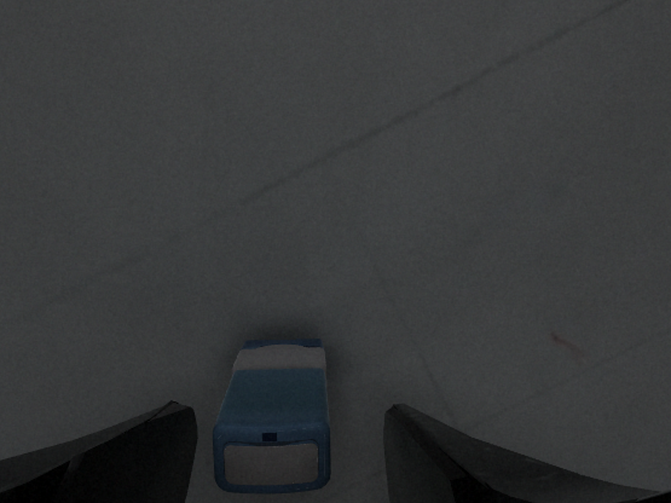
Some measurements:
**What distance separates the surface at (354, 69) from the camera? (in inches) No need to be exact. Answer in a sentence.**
The surface at (354, 69) is at a depth of 6 in.

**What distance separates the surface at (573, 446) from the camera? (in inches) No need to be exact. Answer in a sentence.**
The surface at (573, 446) is at a depth of 6 in.

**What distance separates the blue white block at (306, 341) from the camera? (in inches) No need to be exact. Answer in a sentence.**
The blue white block at (306, 341) is at a depth of 6 in.

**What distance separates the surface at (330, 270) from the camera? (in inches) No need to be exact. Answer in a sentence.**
The surface at (330, 270) is at a depth of 6 in.

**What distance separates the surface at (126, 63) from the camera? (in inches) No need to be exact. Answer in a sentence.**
The surface at (126, 63) is at a depth of 5 in.

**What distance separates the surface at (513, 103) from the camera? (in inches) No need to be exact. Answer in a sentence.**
The surface at (513, 103) is at a depth of 6 in.

